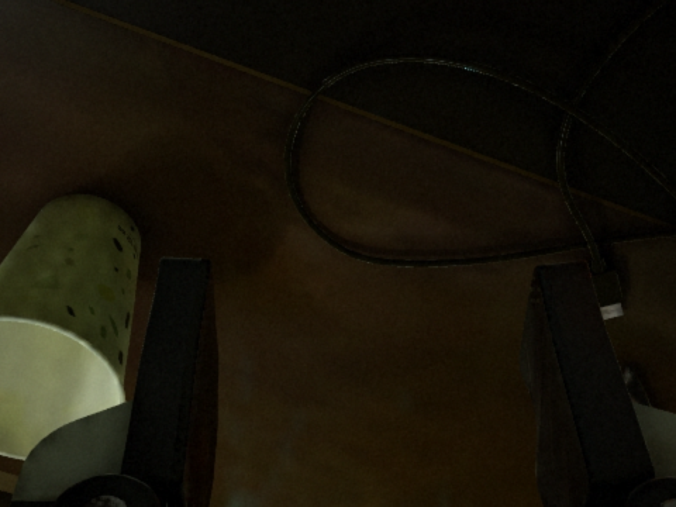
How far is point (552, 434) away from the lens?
0.434 ft

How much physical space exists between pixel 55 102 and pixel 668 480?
1.424 ft

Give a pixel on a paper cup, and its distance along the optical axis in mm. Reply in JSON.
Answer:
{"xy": [71, 309], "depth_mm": 446}

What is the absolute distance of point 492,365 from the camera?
0.59 meters

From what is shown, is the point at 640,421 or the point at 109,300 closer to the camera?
the point at 640,421

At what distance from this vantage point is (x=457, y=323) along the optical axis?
56.9 cm

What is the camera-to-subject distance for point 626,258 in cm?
53.7

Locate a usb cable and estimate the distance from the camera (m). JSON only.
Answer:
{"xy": [607, 279], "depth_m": 0.531}

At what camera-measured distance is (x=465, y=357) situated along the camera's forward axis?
0.58m

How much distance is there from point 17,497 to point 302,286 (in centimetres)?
44.5

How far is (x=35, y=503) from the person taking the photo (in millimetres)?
113

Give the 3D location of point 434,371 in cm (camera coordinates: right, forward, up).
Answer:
(5.4, 59.1, -6.6)

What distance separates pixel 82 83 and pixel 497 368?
0.894ft

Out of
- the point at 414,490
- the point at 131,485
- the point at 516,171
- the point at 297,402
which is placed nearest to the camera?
the point at 131,485

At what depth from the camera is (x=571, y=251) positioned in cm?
53.6

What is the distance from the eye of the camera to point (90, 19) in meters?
0.47

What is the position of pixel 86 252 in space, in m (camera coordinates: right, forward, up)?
(-0.117, 0.484, 0.000)

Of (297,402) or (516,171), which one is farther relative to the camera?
(297,402)

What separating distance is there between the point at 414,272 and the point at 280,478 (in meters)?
0.18
